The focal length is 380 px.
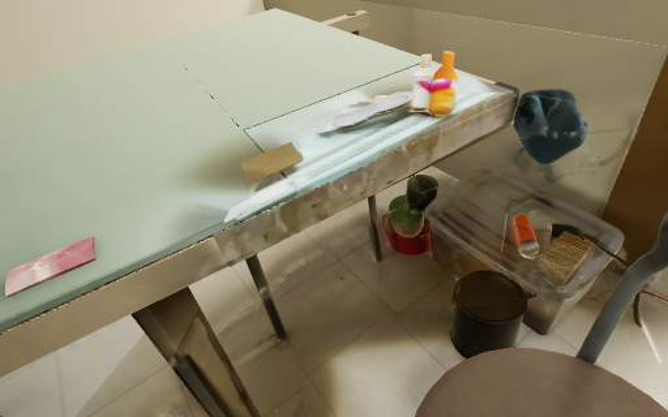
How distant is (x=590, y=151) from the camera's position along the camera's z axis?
43.69 inches

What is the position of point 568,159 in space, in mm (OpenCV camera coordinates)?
(718, -150, 1177)

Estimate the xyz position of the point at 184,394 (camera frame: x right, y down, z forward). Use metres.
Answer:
(-0.417, 0.519, 1.071)

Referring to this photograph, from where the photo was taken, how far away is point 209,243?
0.331m

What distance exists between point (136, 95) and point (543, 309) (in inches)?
40.28

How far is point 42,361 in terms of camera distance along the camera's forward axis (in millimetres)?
1222

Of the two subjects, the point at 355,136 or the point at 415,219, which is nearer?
the point at 355,136

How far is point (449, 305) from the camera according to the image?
1.166 metres

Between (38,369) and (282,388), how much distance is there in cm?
80.1

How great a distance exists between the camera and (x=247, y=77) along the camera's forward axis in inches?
23.02

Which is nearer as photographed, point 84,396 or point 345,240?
point 84,396

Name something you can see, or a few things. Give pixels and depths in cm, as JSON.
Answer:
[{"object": "dark round canister", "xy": [489, 292], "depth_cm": 96.0}, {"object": "pink rectangular slab", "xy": [64, 259], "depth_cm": 30.7}, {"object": "white rag", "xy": [402, 100], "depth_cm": 41.2}, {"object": "plastic storage bin", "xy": [467, 231], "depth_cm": 109.2}, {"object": "pale blue strip", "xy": [411, 120], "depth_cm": 40.9}]

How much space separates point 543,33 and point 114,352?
158.9cm

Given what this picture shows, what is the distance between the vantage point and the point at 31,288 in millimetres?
295

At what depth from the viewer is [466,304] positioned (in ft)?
3.096

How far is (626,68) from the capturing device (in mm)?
939

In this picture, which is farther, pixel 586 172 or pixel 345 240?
pixel 345 240

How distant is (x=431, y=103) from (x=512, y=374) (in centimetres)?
39.1
